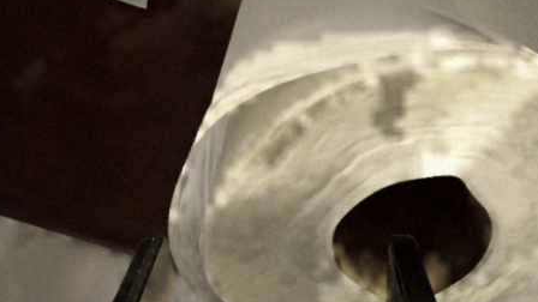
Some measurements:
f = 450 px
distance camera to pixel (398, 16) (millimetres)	134
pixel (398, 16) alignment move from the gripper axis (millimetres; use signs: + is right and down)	35, -57
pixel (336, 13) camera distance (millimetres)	147
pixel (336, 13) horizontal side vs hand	right
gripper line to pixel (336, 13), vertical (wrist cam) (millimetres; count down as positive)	-53
